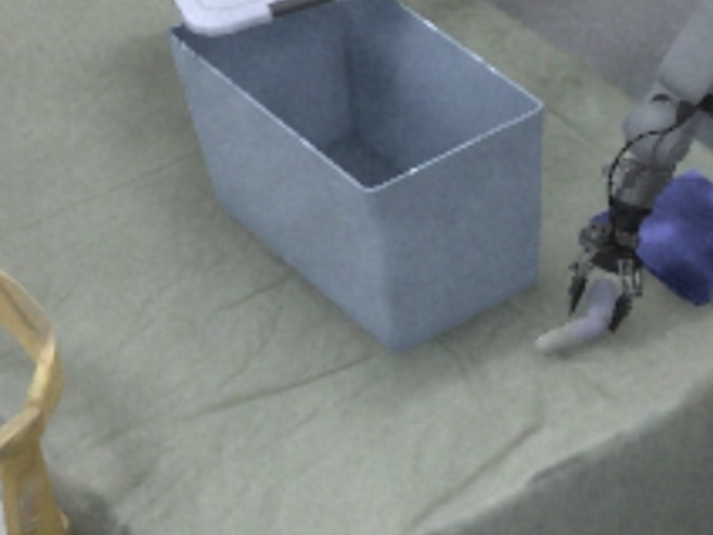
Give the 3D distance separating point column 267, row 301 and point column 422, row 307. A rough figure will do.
Straight line: 29 cm.
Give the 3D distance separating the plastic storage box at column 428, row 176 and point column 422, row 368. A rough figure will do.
Straight line: 32 cm.
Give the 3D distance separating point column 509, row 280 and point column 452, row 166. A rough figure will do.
Straight line: 29 cm.
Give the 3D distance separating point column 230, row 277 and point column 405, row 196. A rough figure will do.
Straight line: 48 cm.
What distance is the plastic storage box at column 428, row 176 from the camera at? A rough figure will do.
Approximately 412 cm.
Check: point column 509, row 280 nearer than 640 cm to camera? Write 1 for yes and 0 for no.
1
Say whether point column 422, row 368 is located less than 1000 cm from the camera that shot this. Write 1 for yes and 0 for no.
1
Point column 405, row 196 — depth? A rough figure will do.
The camera is 412 cm from point column 405, row 196.
